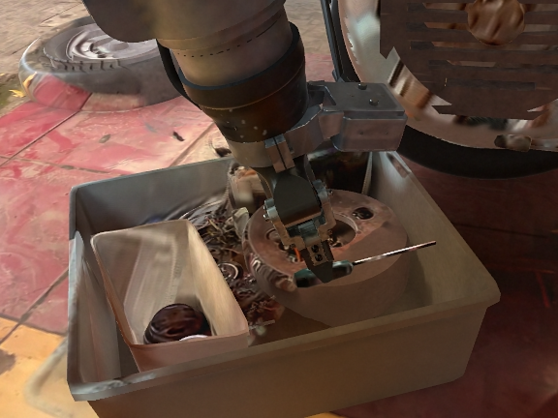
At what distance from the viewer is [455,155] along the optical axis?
0.663 metres

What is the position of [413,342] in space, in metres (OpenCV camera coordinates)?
(0.103, 0.102, 0.410)

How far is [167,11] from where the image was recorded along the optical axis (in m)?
0.237

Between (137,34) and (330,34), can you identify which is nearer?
(137,34)

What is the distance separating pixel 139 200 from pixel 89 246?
0.078m

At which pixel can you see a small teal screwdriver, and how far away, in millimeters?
(345,270), 414 millimeters

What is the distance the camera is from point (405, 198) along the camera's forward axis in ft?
1.763

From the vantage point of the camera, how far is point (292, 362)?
0.393 metres

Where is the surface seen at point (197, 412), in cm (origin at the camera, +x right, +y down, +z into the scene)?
(-6.2, 15.5, 40.9)

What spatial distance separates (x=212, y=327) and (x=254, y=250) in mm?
90

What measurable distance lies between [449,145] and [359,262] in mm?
310

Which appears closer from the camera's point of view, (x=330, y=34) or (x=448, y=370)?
(x=330, y=34)

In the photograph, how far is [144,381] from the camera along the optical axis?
14.32 inches

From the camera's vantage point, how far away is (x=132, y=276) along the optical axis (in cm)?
50.8

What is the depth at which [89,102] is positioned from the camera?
0.967 meters

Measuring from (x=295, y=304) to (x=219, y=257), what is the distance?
0.103 metres

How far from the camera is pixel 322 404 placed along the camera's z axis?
440mm

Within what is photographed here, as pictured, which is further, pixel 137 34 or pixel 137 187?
pixel 137 187
